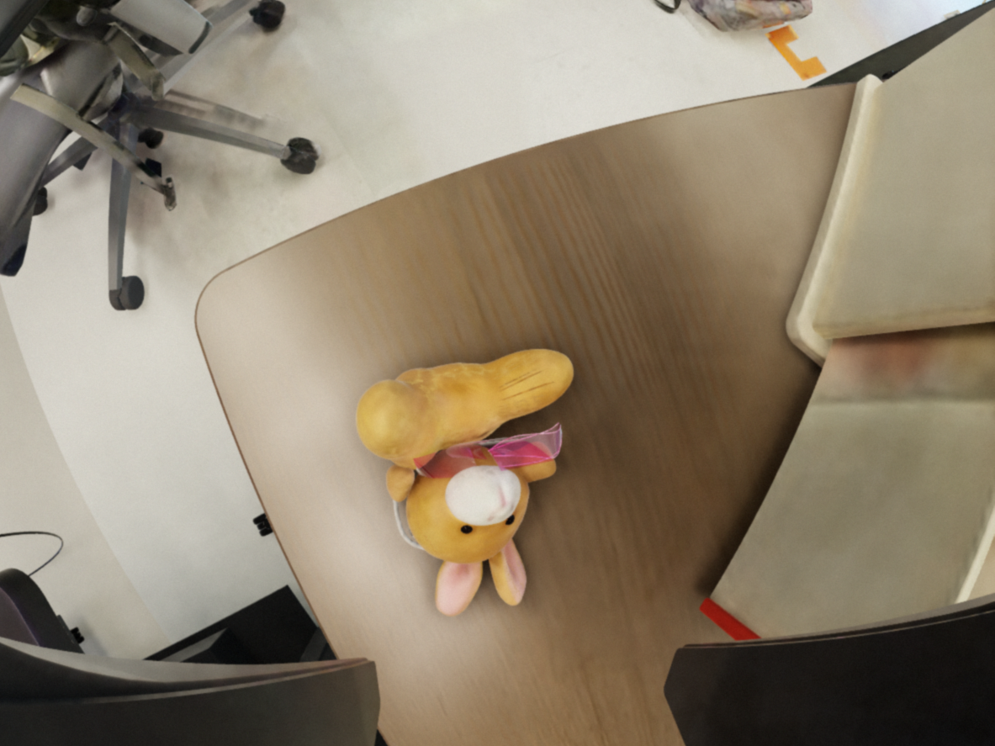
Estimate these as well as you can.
Input: Would the spot at (472,637) remain out ahead of the end effector after it moves 5 cm forward?
Output: yes
Input: gripper pushed 2.4 cm where it points... still short of the orange toy at (401,415)?
Output: yes
Input: The gripper must shift which way to line up with the orange toy at (401,415), left or right?
Output: left
